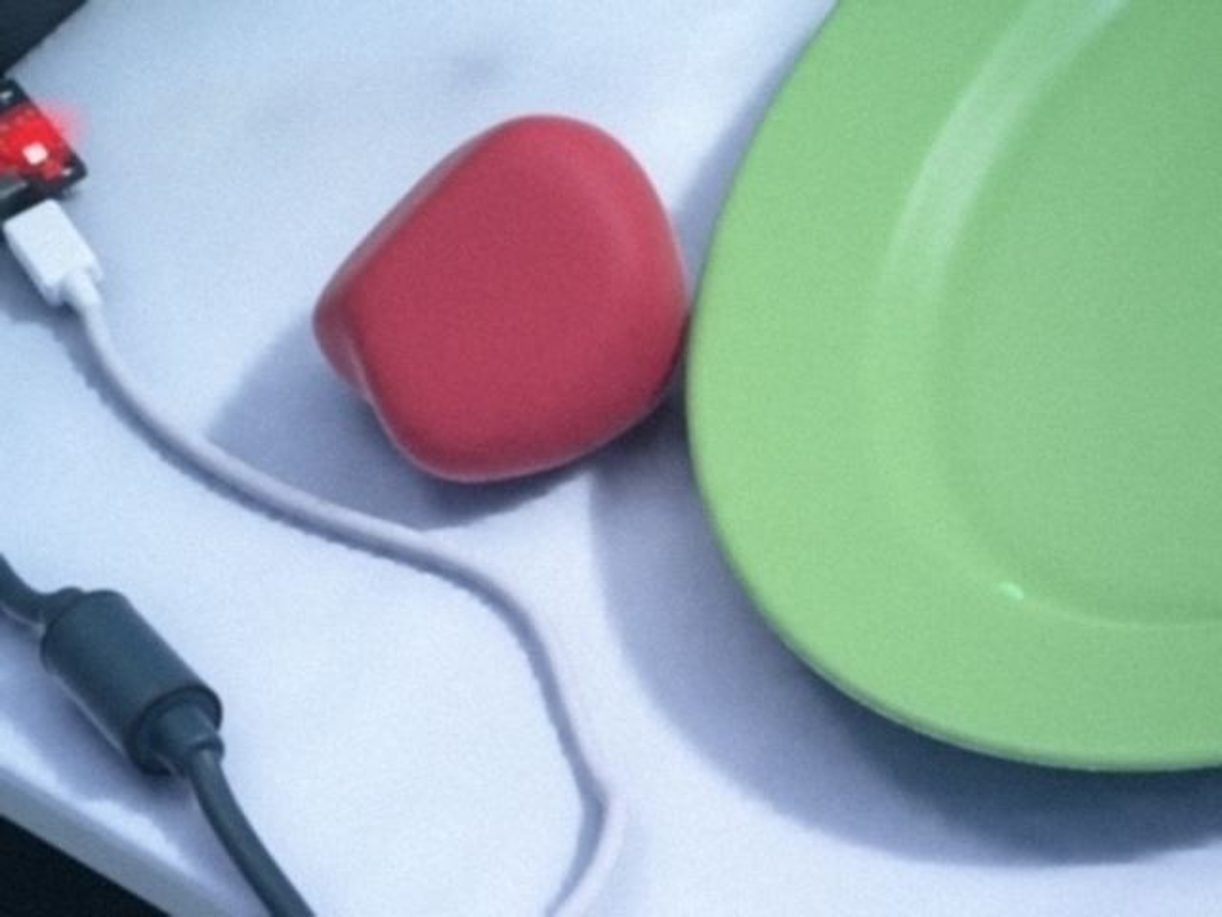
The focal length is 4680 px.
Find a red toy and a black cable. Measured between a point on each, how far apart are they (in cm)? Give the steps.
Red toy: pixel (522, 348), depth ≈ 67.6 cm
Black cable: pixel (102, 623), depth ≈ 67.5 cm
Difference across the image ≈ 7.2 cm
Depth difference = 67.6 - 67.5 = 0.1 cm
Total distance = √(difference across the image² + depth difference²) = √(7.2² + 0.1²) = 7.2 cm
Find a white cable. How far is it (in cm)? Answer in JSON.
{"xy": [79, 268], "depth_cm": 74.2}
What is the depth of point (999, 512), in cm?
66.2
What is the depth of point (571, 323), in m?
0.674
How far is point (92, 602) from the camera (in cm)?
67.8
